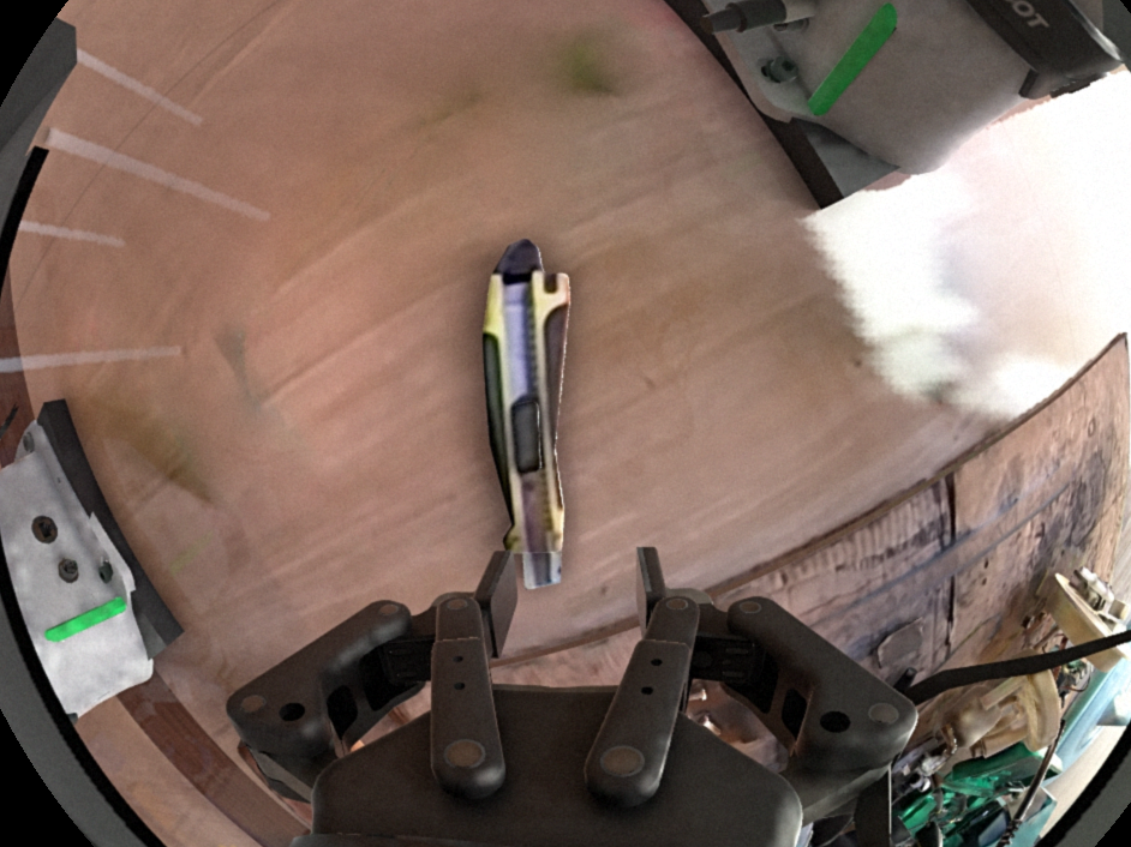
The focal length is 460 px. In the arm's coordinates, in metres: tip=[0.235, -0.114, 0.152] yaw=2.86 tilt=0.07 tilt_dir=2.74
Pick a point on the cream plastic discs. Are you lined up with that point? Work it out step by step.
Cream plastic discs: pixel (975, 721)
Where the gripper would land: (573, 518)
Gap right in the picture: about 0.304 m
Gap up in the picture: about -0.206 m
Picture right, in the arm's axes = (cos(yaw), sin(yaw)) = (cos(2.86), sin(2.86)) = (-0.961, 0.278)
Picture up, in the arm's axes = (-sin(yaw), cos(yaw)) = (-0.278, -0.961)
Move = gap right * picture right + gap up * picture up = 0.304 * (-0.961, 0.278) + (-0.206) * (-0.278, -0.961) = (-0.235, 0.282) m
New position = tip + move = (0.235, -0.114) + (-0.235, 0.282) = (0.000, 0.168) m
Distance to move = sqrt((-0.235)^2 + 0.282^2) = 0.367 m
Lined up (within 0.02 m)? 0.367 >= 0.02, so no
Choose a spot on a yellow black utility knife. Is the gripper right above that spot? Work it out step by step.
Yellow black utility knife: pixel (537, 365)
Where the gripper would land: (573, 518)
Gap right in the picture: about -0.013 m
Gap up in the picture: about 0.072 m
Picture right, in the arm's axes = (cos(yaw), sin(yaw)) = (cos(2.86), sin(2.86)) = (-0.961, 0.278)
Picture up, in the arm's axes = (-sin(yaw), cos(yaw)) = (-0.278, -0.961)
Move = gap right * picture right + gap up * picture up = -0.013 * (-0.961, 0.278) + 0.072 * (-0.278, -0.961) = (-0.008, -0.073) m
New position = tip + move = (0.235, -0.114) + (-0.008, -0.073) = (0.227, -0.187) m
Distance to move = sqrt((-0.008)^2 + (-0.073)^2) = 0.073 m
Lined up (within 0.02 m)? 0.073 >= 0.02, so no
